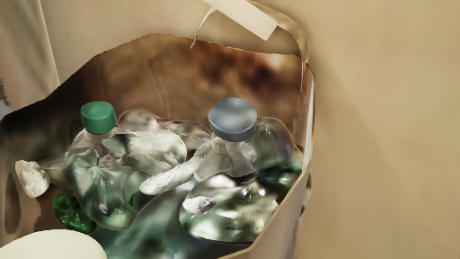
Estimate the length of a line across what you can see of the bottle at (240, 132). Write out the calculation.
Actual size ≈ 7.0 cm
Edge pixels: (237, 98), (245, 175)
Size in the image = sqrt((245 - 237)^2 + (175 - 98)^2) = 77 px
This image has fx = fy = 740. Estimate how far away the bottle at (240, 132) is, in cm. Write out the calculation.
Distance = focal length * actual size / size in the image = 740 * 7.0 / 77 = 67.3 cm
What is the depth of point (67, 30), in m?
0.79
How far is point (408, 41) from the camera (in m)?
0.64
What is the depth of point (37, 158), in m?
0.68
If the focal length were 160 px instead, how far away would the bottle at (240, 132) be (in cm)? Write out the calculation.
Distance = focal length * actual size / size in the image = 160 * 7.0 / 77 = 14.5 cm
